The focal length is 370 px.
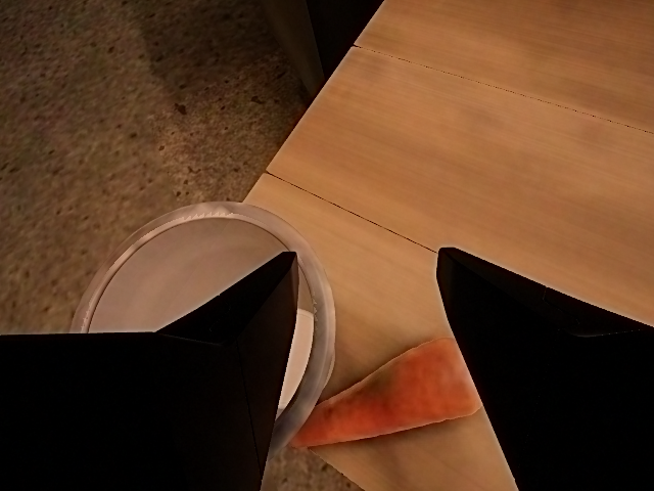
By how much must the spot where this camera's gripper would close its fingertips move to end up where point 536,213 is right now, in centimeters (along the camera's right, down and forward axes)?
(13.0, -2.8, 13.9)

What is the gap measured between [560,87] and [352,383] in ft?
0.877

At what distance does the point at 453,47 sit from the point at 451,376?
27.0 cm

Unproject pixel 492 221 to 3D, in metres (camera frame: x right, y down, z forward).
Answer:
(0.114, -0.017, 0.254)

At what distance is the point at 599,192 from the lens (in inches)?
9.73

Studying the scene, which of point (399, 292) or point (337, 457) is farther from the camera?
point (399, 292)

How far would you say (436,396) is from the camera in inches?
7.41

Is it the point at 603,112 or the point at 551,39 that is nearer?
the point at 603,112

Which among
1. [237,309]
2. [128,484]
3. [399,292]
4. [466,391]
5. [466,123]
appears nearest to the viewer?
[128,484]

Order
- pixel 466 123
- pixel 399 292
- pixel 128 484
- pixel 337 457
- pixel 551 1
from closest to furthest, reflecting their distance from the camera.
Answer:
pixel 128 484
pixel 337 457
pixel 399 292
pixel 466 123
pixel 551 1

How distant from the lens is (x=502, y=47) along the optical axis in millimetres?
304

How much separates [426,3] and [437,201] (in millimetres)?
201

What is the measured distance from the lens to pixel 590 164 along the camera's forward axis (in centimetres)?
25.5

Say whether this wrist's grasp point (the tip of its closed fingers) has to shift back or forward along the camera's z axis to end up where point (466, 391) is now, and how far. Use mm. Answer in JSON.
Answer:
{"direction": "forward", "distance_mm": 74}

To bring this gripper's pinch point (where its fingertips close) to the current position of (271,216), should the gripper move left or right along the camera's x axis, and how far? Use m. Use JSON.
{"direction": "left", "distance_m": 0.034}

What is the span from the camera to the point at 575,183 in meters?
0.252

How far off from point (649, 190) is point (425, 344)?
0.184m

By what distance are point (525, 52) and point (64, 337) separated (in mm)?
360

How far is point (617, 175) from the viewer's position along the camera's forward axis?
0.817 ft

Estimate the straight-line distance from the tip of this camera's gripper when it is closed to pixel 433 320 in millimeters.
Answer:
145

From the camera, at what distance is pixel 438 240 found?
0.839 ft

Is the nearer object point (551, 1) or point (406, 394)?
point (406, 394)

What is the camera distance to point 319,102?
0.318 meters

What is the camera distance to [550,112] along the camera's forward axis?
27.5 centimetres

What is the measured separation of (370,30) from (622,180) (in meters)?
0.238

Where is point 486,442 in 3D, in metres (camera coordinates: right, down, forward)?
(0.091, 0.112, 0.209)

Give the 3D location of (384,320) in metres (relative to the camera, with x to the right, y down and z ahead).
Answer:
(0.038, 0.050, 0.244)
